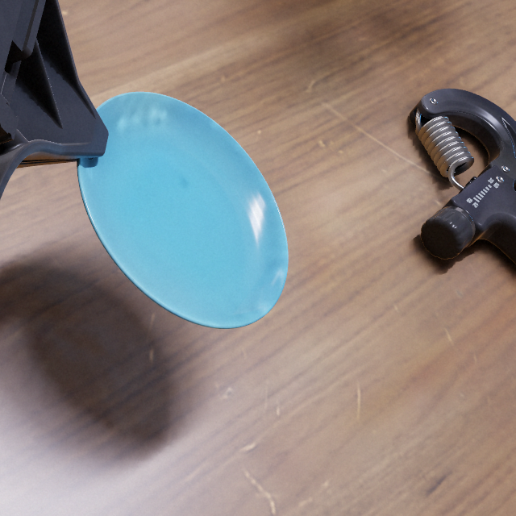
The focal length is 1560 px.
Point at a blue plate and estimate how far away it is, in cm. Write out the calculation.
Location: (176, 168)
Opposite edges: (102, 103), (262, 317)
Apparent size = √((262 - 102)² + (317 - 103)²) = 267 px
Real size ≈ 9.9 cm
Distance from the camera = focal length · real size / apparent size = 1560 · 9.9 / 267 = 57.8 cm
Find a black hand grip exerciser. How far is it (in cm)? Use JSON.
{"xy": [443, 240], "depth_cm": 71.9}
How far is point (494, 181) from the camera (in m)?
0.747
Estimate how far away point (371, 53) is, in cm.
79.4
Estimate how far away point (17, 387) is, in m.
0.598
